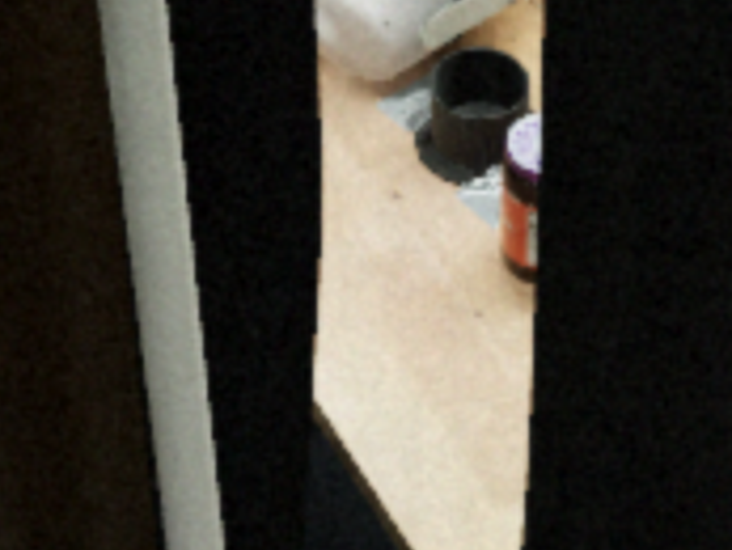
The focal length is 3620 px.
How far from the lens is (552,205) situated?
1781 millimetres

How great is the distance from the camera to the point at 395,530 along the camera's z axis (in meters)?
2.67

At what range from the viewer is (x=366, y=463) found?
2.70 m

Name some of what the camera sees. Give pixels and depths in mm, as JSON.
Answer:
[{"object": "black holder", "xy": [480, 116], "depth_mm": 2925}]

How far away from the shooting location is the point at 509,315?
2.79 m

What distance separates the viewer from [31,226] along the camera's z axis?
179.1cm

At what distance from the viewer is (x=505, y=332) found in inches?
109.51

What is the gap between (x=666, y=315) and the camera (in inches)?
76.34

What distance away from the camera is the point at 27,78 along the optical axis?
1.72m
